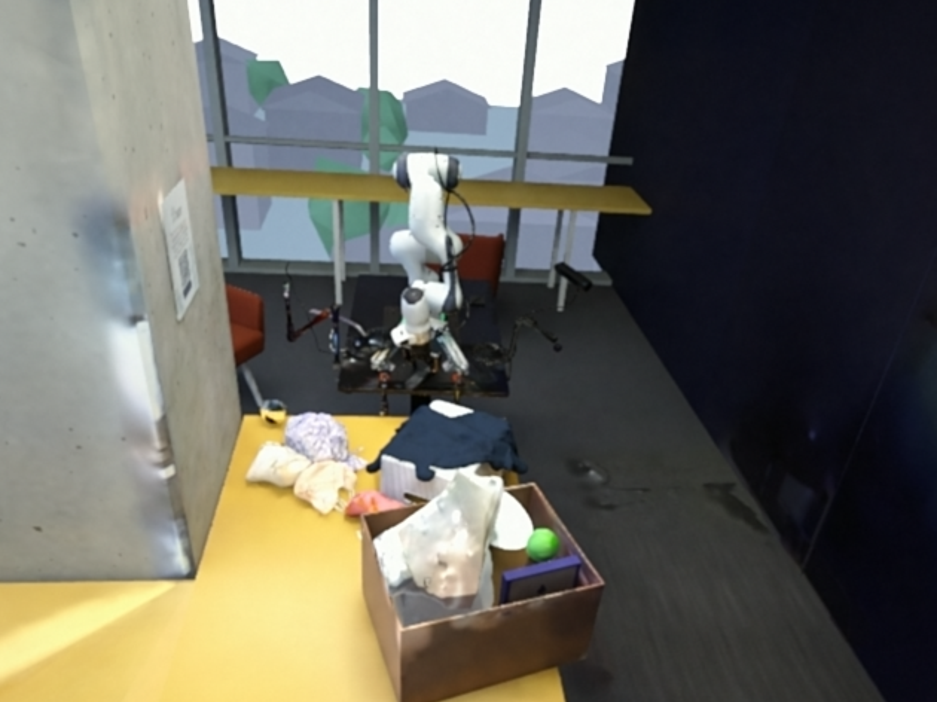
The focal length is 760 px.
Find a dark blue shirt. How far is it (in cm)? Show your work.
Position in the image: (424, 429)
Edge pixels: (386, 443), (516, 443)
Size in the image = 516 - 386 = 130 px
Physical size ≈ 41.3 cm
Depth = focal length × physical size / size in the image = 760 × 41.3 / 130 = 241.4 cm
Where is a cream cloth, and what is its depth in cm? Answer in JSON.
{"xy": [265, 464], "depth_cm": 230.4}
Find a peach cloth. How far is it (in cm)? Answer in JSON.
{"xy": [316, 491], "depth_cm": 229.5}
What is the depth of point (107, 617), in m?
1.870
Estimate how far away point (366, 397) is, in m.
4.151
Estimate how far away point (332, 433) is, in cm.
241.4
